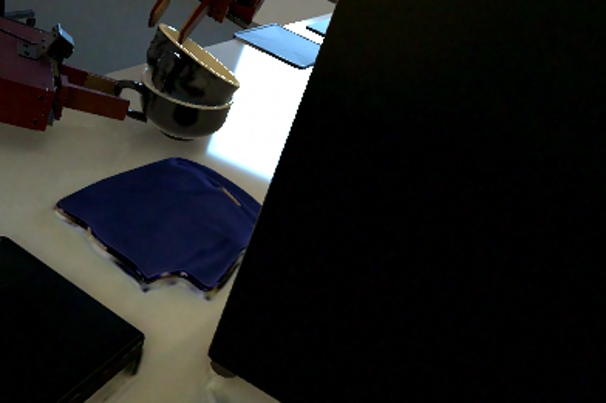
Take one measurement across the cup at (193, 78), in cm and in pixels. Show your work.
True size ≈ 9.7 cm
Edge pixels: (148, 46), (225, 101)
Size in the image = √((225 − 148)² + (101 − 46)²) = 95 px
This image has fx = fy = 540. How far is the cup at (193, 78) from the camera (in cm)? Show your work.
Depth = focal length × true size / size in the image = 540 × 9.7 / 95 = 55.1 cm
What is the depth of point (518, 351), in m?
0.267
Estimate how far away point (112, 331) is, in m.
0.357
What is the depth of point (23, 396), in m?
0.302
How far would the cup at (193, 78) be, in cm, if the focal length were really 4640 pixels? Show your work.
Depth = focal length × true size / size in the image = 4640 × 9.7 / 95 = 473.8 cm
